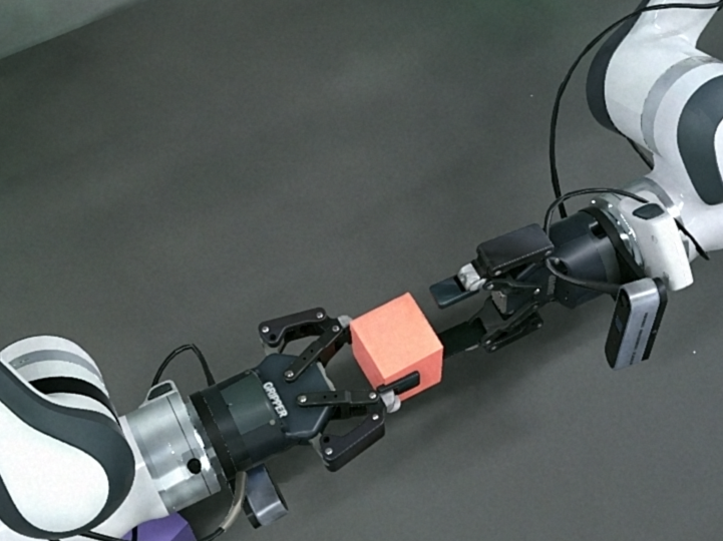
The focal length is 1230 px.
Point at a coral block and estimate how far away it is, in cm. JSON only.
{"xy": [409, 338], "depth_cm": 101.1}
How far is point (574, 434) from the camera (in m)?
1.249
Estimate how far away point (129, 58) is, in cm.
154.3
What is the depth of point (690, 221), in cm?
105.0
